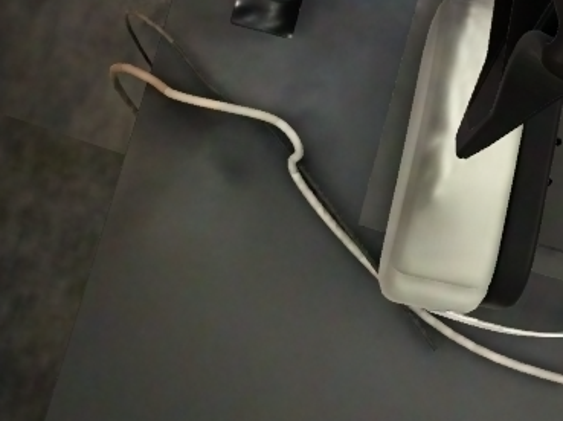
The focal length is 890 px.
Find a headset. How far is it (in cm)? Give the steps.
Location: (472, 217)
Endpoints: (382, 292), (555, 150)
Size in pixels = √((555 − 382)² + (292 − 150)²) = 224 px
True size ≈ 11.7 cm
Distance from the camera = focal length × true size / size in pixels = 890 × 11.7 / 224 = 46.5 cm
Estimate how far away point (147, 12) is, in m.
1.56
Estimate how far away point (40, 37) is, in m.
1.55
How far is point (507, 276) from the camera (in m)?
0.46
